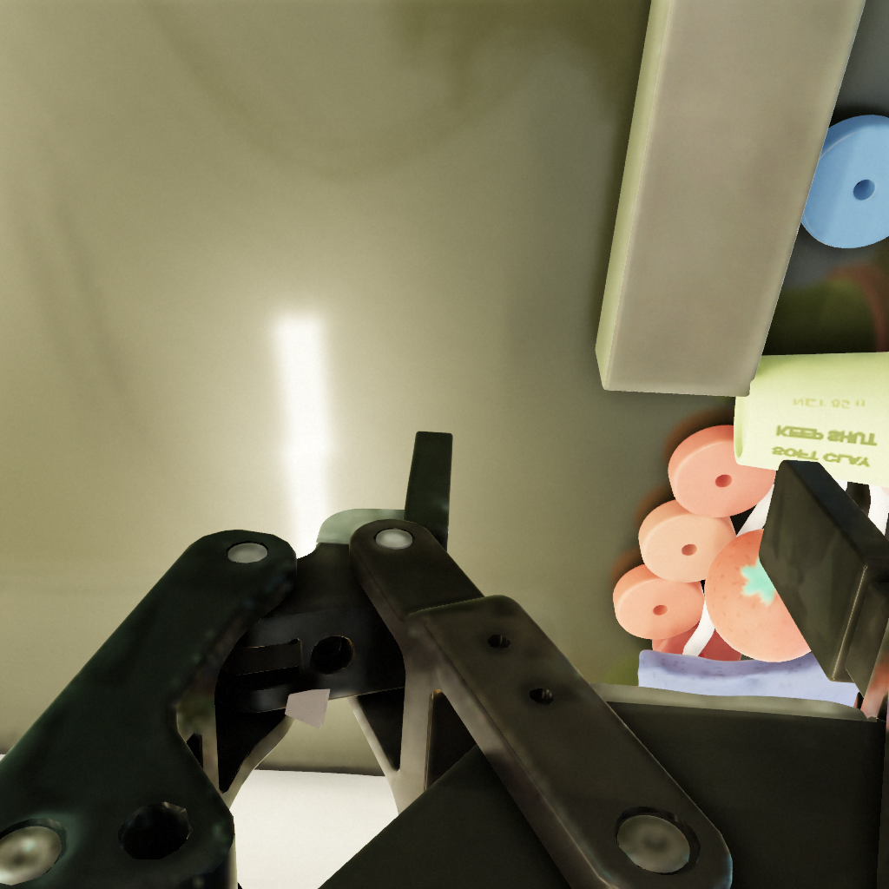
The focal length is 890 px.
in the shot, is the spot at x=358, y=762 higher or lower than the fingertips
The spot at x=358, y=762 is lower in the shot.
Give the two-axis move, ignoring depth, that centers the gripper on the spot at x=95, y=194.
Slide 14.2 cm left and 3.6 cm up.
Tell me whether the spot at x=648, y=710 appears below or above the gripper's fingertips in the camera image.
The spot at x=648, y=710 appears below the gripper's fingertips in the camera image.
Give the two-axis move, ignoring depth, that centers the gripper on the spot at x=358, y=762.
Slide 7.9 cm left and 25.5 cm down.
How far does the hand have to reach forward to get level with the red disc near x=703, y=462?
Estimated 13.6 cm.
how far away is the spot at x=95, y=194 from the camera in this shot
The depth is 27.4 cm.
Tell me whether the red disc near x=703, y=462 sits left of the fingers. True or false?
False
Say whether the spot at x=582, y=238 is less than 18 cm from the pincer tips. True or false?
True
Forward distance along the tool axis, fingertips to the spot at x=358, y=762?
About 19.5 cm along the axis.
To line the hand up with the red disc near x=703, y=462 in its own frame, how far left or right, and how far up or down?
It's 5.8 cm right and 5.7 cm down.
